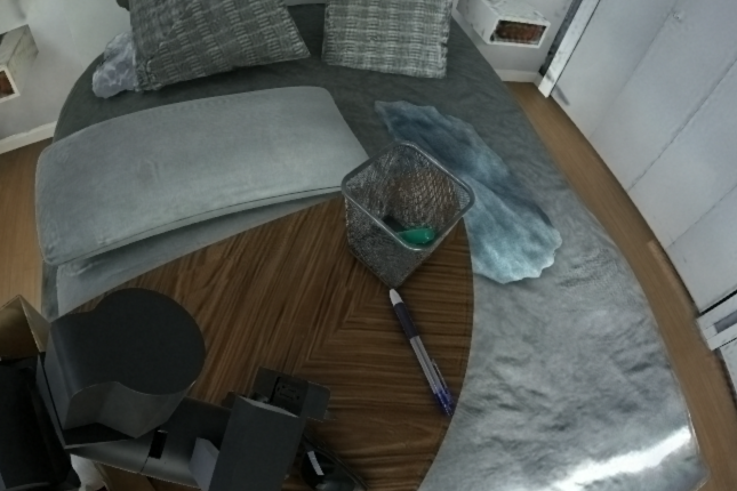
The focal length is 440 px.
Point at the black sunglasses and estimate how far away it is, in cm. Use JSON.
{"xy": [337, 482], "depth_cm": 35.2}
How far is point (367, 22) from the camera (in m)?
1.238
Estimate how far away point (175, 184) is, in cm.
75.5
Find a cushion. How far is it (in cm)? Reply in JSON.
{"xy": [178, 25], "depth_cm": 99.0}
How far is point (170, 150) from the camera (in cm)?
76.7
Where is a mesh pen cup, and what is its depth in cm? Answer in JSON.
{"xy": [391, 225], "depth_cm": 48.9}
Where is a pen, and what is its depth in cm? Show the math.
Position in the image: (414, 339)
Opposite edges: (393, 289), (452, 414)
Size in pixels = √((452 - 393)² + (414 - 289)²) = 138 px
Physical size ≈ 13.9 cm
Depth = focal length × physical size / size in pixels = 440 × 13.9 / 138 = 44.3 cm
